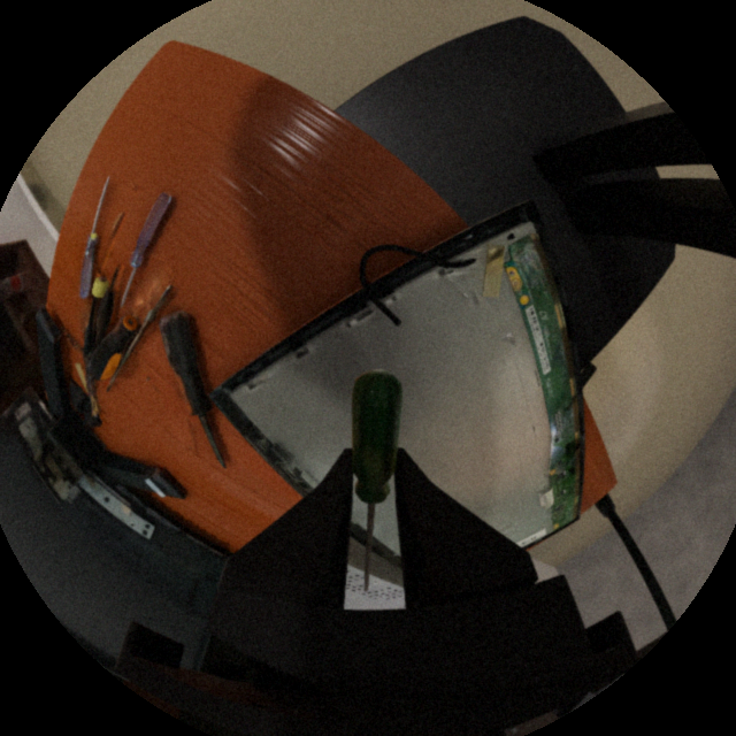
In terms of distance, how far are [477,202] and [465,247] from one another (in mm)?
261

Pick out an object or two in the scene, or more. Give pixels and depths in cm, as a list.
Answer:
- green circuit board (542, 335): 14.6 cm
- black handled screwdriver (169, 329): 14.2 cm
- orange black screwdriver (107, 354): 14.7 cm
- long green handled screwdriver (367, 392): 8.9 cm
- black cable (439, 261): 12.7 cm

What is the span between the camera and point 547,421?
178 millimetres

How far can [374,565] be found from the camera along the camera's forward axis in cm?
25.7

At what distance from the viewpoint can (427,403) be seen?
167 millimetres

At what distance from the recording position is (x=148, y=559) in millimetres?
199

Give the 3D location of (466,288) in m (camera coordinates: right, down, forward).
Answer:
(0.053, -0.043, 0.137)

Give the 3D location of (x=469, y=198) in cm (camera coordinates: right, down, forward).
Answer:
(14.0, -23.3, 31.1)

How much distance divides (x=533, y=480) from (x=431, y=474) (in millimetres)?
106

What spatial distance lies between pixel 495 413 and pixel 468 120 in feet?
1.29

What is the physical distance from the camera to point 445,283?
136 mm

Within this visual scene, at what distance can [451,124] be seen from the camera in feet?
0.86

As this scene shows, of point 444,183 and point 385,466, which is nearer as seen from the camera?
point 385,466

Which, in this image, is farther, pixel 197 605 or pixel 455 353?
pixel 197 605

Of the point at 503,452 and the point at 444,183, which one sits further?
the point at 444,183

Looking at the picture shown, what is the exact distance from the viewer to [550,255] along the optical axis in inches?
5.04

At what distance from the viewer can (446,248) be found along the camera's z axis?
13.5cm

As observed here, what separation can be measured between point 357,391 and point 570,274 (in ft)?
1.49
